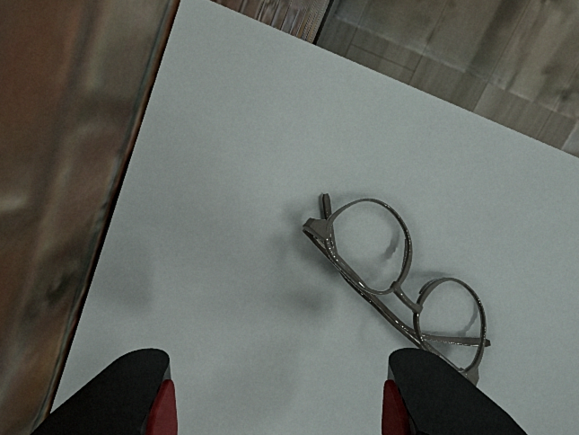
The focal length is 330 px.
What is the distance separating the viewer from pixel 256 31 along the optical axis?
193 millimetres

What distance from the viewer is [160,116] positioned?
0.205 m

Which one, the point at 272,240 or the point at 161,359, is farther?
the point at 272,240

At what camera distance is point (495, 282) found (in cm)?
21.3

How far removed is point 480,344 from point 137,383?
19.5cm

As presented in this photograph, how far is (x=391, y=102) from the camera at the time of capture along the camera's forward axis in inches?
7.72

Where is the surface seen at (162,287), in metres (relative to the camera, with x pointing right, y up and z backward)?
(-0.088, -0.048, -0.227)

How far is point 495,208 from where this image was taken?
0.204m

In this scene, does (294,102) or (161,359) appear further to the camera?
(294,102)

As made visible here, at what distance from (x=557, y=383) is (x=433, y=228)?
13.5 centimetres

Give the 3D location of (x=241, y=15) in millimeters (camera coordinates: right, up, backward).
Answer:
(-28, 118, -192)

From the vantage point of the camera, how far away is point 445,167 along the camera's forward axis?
0.201 m

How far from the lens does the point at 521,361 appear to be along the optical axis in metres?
0.221

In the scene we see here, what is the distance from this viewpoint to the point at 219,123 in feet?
0.669

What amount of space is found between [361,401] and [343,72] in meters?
0.218

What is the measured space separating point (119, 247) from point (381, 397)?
8.21 inches

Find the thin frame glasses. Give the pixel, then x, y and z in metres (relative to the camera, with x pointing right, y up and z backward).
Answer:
(383,245), at (0.055, -0.016, -0.194)

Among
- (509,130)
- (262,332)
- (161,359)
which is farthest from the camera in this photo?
(262,332)
